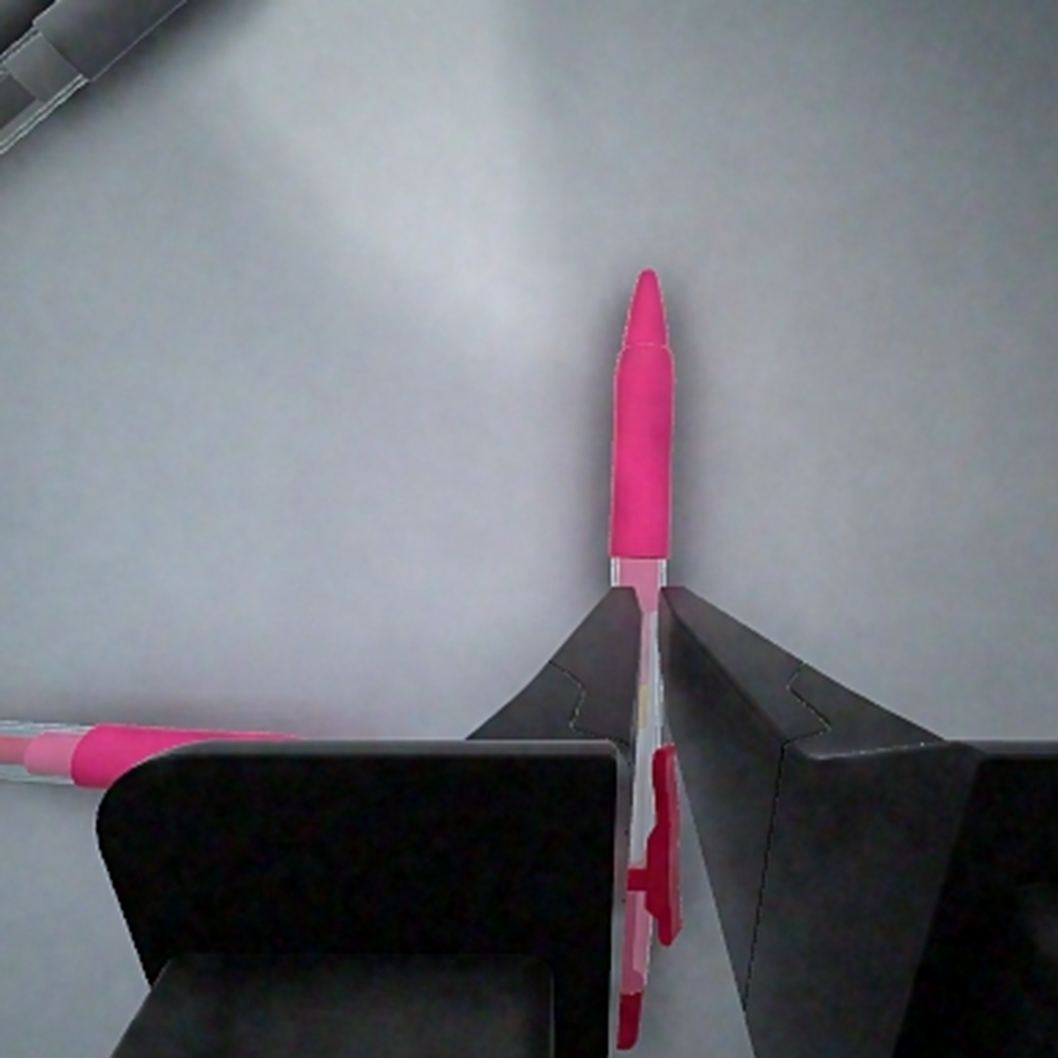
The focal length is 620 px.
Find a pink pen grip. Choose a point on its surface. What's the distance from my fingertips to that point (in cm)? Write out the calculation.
Where the fingertips would meet: pixel (642, 617), depth ≈ 10.8 cm
Pink pen grip: pixel (634, 541), depth ≈ 11.6 cm
Forward = object depth - fingertip depth = 11.6 - 10.8 = 0.8 cm
Right of the fingertips ≈ 0.0 cm
Down from the fingertips ≈ -1.3 cm
Straight-line distance = sqrt(forward^2 + right^2 + down^2) = sqrt(0.8^2 + 0.0^2 + (-1.3)^2) = 1.5 cm
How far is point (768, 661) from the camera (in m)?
0.07
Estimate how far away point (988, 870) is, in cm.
3.5
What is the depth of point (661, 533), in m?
0.12
